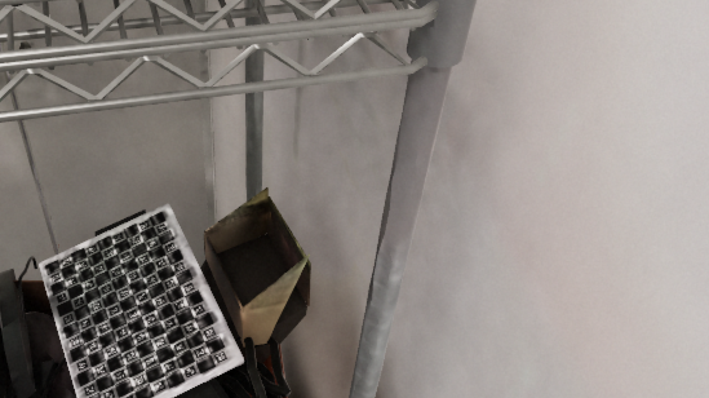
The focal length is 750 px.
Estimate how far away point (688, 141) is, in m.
0.38
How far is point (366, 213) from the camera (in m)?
0.86
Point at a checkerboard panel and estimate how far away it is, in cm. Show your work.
Pixel: (124, 359)
Edge pixels: (63, 350), (206, 283)
Size in the image = sqrt((206 - 63)**2 + (350 - 283)**2) = 158 px
True size ~ 19.8 cm
Distance = focal length * true size / size in the image = 750 * 19.8 / 158 = 94.0 cm
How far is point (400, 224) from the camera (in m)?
0.56
